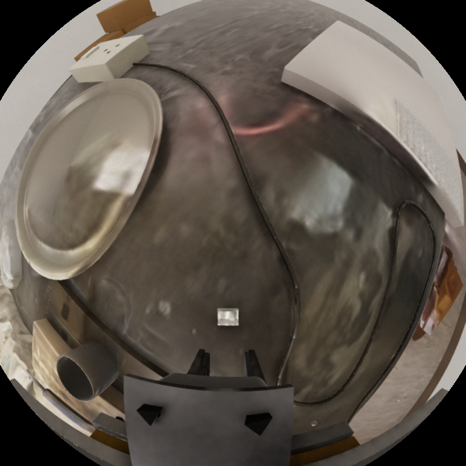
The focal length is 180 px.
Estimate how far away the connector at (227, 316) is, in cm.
13.7
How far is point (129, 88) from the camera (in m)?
0.150
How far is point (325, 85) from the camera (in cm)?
13.8
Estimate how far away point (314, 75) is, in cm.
14.0
